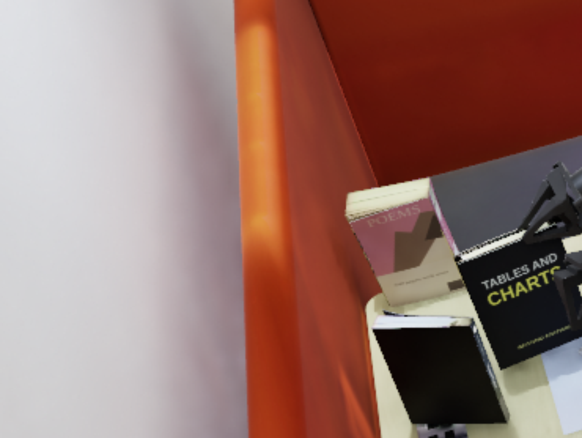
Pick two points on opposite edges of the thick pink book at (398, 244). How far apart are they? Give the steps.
Actual span ≈ 13.0 cm
Endpoints: (366, 257), (446, 225)
Apparent span = √((446 − 366)² + (257 − 225)²) = 86 px
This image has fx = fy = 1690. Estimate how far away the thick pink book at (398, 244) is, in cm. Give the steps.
Distance from the camera = focal length × actual span / apparent span = 1690 × 13.0 / 86 = 255.5 cm
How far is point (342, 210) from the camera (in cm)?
275.5
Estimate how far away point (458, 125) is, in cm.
329.6
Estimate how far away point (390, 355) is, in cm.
231.7
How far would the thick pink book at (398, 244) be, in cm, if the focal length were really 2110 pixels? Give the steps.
Distance from the camera = focal length × actual span / apparent span = 2110 × 13.0 / 86 = 319.0 cm
